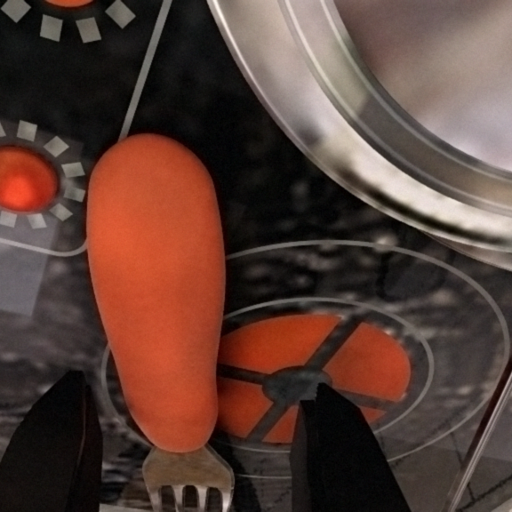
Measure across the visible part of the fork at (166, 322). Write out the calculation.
True size ≈ 2.1 cm
Edges: (104, 326), (222, 320)
Size in the image = √((222 − 104)² + (326 − 320)²) = 118 px
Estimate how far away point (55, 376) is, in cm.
14.1
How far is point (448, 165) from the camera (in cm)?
6.5
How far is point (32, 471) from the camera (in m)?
0.10
